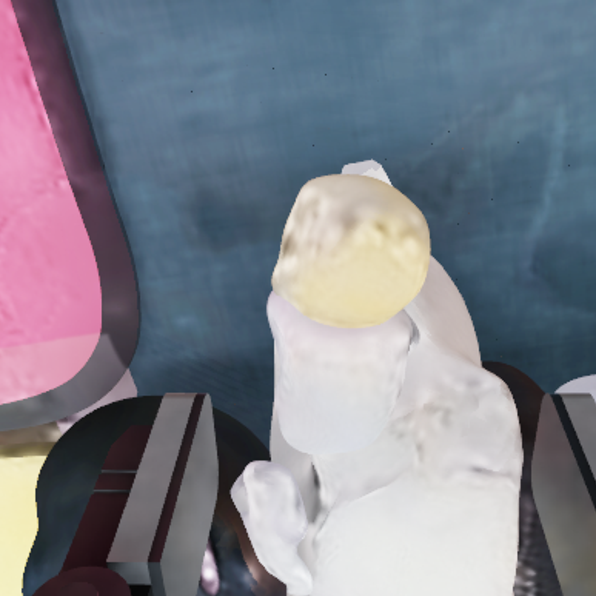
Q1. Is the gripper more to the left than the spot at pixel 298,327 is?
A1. no

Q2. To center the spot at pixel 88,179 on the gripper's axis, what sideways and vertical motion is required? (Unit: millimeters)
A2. It's 65 mm left and 19 mm up in the gripper's frame.

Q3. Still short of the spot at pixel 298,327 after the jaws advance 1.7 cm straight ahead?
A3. yes

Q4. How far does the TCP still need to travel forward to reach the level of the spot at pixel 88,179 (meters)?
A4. The spot at pixel 88,179 is 0.073 m ahead.

